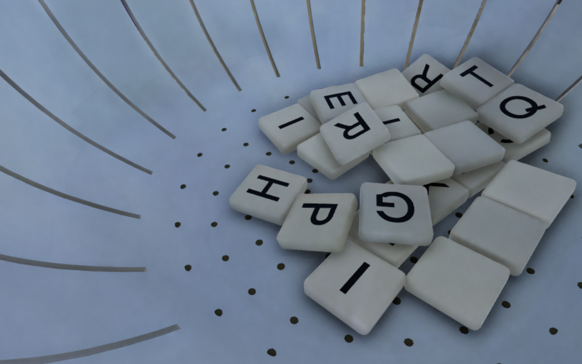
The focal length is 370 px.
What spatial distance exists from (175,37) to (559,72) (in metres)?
0.142

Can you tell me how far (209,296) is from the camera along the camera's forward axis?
93 mm

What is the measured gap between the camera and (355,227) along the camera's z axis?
104 millimetres

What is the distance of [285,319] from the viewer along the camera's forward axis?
90 mm

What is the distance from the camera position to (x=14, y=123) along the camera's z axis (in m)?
0.095

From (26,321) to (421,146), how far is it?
0.111 metres

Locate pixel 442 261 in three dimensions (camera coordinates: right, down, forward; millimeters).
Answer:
(39, 20, 94)

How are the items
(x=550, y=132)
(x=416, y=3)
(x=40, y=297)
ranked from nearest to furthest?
(x=40, y=297) → (x=550, y=132) → (x=416, y=3)

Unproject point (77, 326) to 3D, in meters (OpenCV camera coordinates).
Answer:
(-0.039, 0.027, 0.069)

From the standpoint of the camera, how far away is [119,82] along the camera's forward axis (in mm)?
127

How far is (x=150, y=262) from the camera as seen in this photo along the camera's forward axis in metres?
0.095

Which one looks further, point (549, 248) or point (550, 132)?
point (550, 132)

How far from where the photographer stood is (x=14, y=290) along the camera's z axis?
0.222 feet

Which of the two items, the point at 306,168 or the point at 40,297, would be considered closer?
the point at 40,297

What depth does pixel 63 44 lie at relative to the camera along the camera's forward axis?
4.50 inches

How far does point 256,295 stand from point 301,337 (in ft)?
0.053
